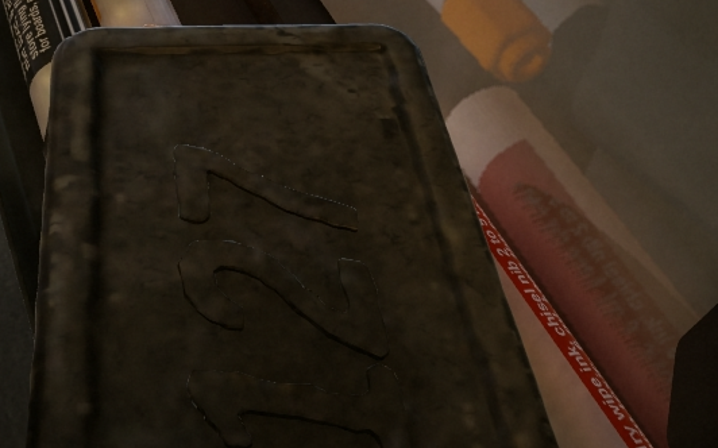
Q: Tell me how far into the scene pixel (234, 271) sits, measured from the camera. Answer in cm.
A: Looks like 9.2 cm.
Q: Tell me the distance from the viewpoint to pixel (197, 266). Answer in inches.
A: About 3.6 in from the camera.
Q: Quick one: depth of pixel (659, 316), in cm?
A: I'd estimate 11.9 cm.
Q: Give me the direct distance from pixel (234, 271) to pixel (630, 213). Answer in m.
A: About 0.058 m apart.
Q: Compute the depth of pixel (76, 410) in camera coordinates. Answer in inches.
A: I'd estimate 3.1 in.
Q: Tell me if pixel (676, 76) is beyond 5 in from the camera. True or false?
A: False
